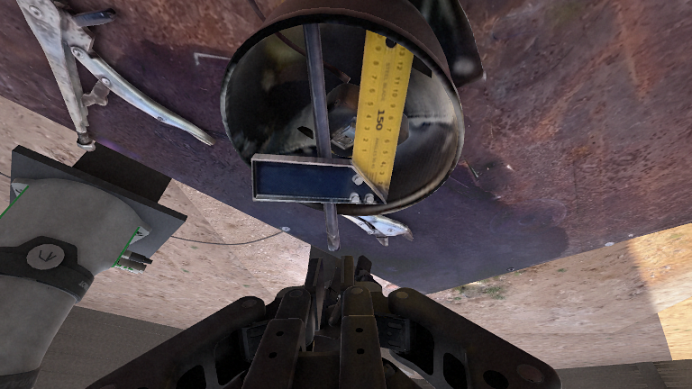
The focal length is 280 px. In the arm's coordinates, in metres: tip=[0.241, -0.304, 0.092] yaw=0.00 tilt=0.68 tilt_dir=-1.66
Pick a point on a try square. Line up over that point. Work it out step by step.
Try square: pixel (375, 172)
Spot straight below the gripper: (343, 132)
Error right in the picture ≈ 0.029 m
Error up in the picture ≈ -0.024 m
Picture right, in the arm's axes = (cos(yaw), sin(yaw)) = (cos(0.00), sin(0.00)) = (1.000, 0.000)
Picture up, in the arm's axes = (-sin(yaw), cos(yaw)) = (0.000, 1.000)
Move = error right * picture right + error up * picture up = 0.029 * (1.000, 0.000) + (-0.024) * (0.000, 1.000) = (0.029, -0.024) m
Target = tip + move = (0.241, -0.304) + (0.029, -0.024) = (0.270, -0.328) m
Length of the move = sqrt(0.029^2 + (-0.024)^2) = 0.038 m
Lined up before the move (within 0.02 m)? 0.038 >= 0.02, so no
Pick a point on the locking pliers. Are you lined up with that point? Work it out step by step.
Locking pliers: pixel (380, 229)
Spot straight below the gripper: (343, 132)
Error right in the picture ≈ 0.051 m
Error up in the picture ≈ -0.250 m
Picture right, in the arm's axes = (cos(yaw), sin(yaw)) = (cos(0.00), sin(0.00)) = (1.000, 0.000)
Picture up, in the arm's axes = (-sin(yaw), cos(yaw)) = (0.000, 1.000)
Move = error right * picture right + error up * picture up = 0.051 * (1.000, 0.000) + (-0.250) * (0.000, 1.000) = (0.051, -0.250) m
Target = tip + move = (0.241, -0.304) + (0.051, -0.250) = (0.292, -0.554) m
Length of the move = sqrt(0.051^2 + (-0.250)^2) = 0.255 m
Lined up (within 0.02 m)? 0.255 >= 0.02, so no
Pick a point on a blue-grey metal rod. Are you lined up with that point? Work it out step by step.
Blue-grey metal rod: pixel (313, 66)
Spot straight below the gripper: (343, 132)
Error right in the picture ≈ -0.020 m
Error up in the picture ≈ 0.057 m
Picture right, in the arm's axes = (cos(yaw), sin(yaw)) = (cos(0.00), sin(0.00)) = (1.000, 0.000)
Picture up, in the arm's axes = (-sin(yaw), cos(yaw)) = (0.000, 1.000)
Move = error right * picture right + error up * picture up = -0.020 * (1.000, 0.000) + 0.057 * (0.000, 1.000) = (-0.020, 0.057) m
Target = tip + move = (0.241, -0.304) + (-0.020, 0.057) = (0.221, -0.247) m
Length of the move = sqrt((-0.020)^2 + 0.057^2) = 0.060 m
Lined up (within 0.02 m)? 0.060 >= 0.02, so no
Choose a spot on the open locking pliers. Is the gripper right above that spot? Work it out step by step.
Open locking pliers: pixel (62, 22)
Spot straight below the gripper: (343, 132)
Error right in the picture ≈ -0.249 m
Error up in the picture ≈ 0.074 m
Picture right, in the arm's axes = (cos(yaw), sin(yaw)) = (cos(0.00), sin(0.00)) = (1.000, 0.000)
Picture up, in the arm's axes = (-sin(yaw), cos(yaw)) = (0.000, 1.000)
Move = error right * picture right + error up * picture up = -0.249 * (1.000, 0.000) + 0.074 * (0.000, 1.000) = (-0.249, 0.074) m
Target = tip + move = (0.241, -0.304) + (-0.249, 0.074) = (-0.008, -0.230) m
Length of the move = sqrt((-0.249)^2 + 0.074^2) = 0.260 m
Lined up (within 0.02 m)? 0.260 >= 0.02, so no
